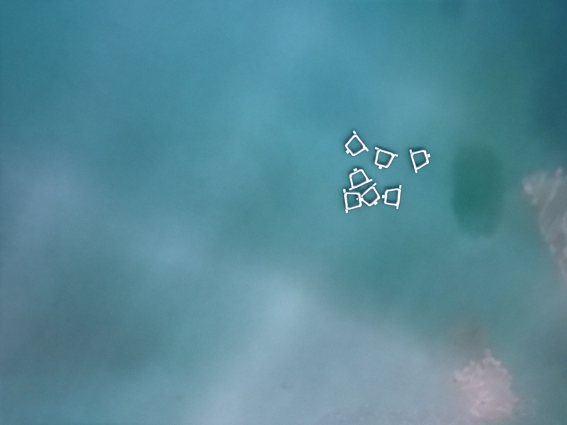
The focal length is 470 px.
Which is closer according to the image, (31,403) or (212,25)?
(212,25)

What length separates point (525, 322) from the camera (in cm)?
27.2

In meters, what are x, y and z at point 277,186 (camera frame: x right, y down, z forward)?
(-0.003, -0.013, 0.229)

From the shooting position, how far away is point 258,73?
213 mm

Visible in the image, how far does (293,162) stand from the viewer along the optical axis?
227 mm

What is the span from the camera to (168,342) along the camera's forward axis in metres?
0.246

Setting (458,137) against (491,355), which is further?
(491,355)

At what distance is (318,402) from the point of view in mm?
269

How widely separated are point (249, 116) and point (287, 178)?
0.035 metres

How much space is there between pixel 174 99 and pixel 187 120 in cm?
1.1

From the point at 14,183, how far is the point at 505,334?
0.891ft

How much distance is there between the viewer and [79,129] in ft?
0.689

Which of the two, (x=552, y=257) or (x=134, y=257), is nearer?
(x=134, y=257)

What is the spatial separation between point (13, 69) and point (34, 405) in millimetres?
169

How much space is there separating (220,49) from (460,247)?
159 millimetres

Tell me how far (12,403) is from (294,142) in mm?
199

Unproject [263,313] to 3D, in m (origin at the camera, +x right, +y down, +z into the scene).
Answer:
(-0.010, 0.053, 0.248)

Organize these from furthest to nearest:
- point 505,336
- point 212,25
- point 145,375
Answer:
1. point 505,336
2. point 145,375
3. point 212,25

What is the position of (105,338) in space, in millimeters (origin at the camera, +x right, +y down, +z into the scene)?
(-91, 64, 240)

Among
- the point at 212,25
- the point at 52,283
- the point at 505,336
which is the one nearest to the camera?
the point at 212,25

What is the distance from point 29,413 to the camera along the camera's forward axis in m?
0.247

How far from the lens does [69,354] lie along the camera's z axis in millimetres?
240

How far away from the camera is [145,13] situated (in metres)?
0.200
